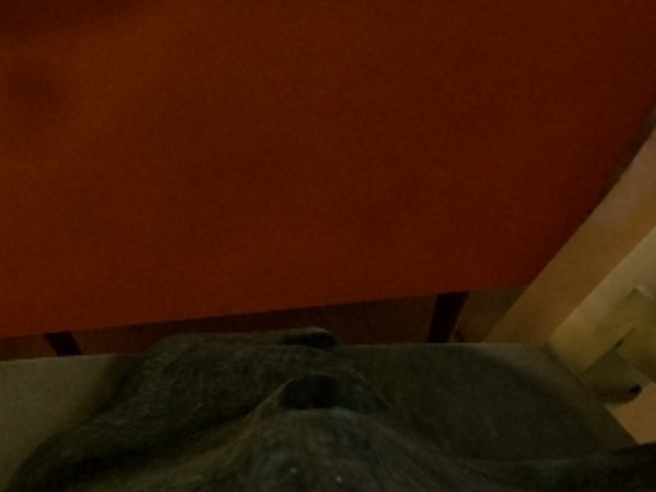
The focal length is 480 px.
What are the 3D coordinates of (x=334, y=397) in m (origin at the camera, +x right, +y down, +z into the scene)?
(-0.003, 0.051, 0.174)

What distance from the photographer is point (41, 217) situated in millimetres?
410

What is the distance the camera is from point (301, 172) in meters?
0.46

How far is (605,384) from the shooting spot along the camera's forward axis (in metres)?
0.35

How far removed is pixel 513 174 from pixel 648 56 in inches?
4.59

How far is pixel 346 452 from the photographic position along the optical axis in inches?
4.95

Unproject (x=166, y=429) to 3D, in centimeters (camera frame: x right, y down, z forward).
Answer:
(-7.6, 8.4, 20.8)

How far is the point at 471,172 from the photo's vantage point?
510 millimetres

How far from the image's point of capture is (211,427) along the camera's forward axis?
0.20m

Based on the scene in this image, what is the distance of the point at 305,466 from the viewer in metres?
0.12

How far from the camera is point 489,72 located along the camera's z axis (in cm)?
43.3

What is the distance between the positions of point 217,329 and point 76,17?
0.67m

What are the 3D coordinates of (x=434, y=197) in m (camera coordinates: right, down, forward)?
(0.079, -0.046, 0.522)

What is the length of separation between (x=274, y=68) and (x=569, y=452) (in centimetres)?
29.0

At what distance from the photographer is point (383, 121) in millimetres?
439

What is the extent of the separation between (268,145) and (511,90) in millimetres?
188
